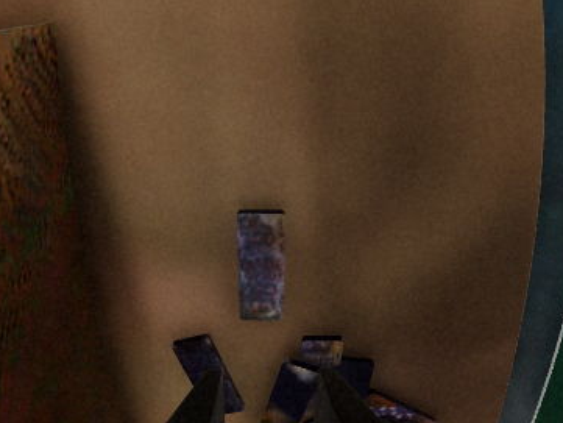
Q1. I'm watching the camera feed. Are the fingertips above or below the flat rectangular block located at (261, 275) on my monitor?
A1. In the image, the fingertips are below the flat rectangular block located at (261, 275).

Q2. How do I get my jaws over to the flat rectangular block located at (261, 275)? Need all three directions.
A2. 0.2 centimetres to the left, 1.4 centimetres up and 2.2 centimetres forward.

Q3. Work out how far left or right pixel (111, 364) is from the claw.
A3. Maybe 4.3 centimetres to the left.

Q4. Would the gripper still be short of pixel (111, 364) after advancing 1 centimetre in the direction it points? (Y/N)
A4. Y.

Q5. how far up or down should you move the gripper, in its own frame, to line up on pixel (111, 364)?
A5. Move the gripper 1.8 centimetres down.

